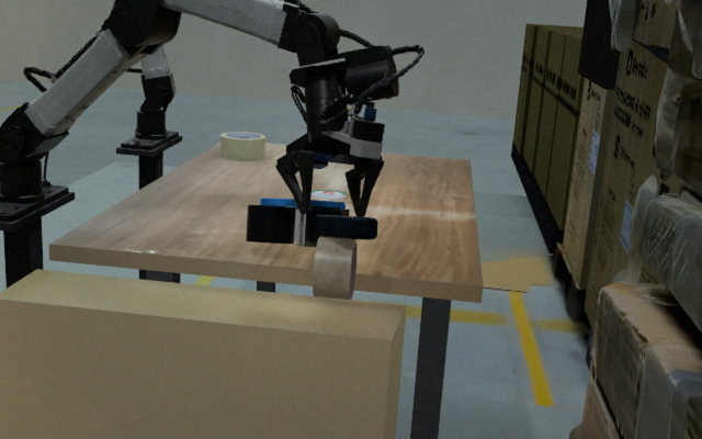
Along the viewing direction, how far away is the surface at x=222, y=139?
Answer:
1.853 meters
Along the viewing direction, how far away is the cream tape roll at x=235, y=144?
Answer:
1.833 meters
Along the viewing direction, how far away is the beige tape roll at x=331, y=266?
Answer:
1.078 meters
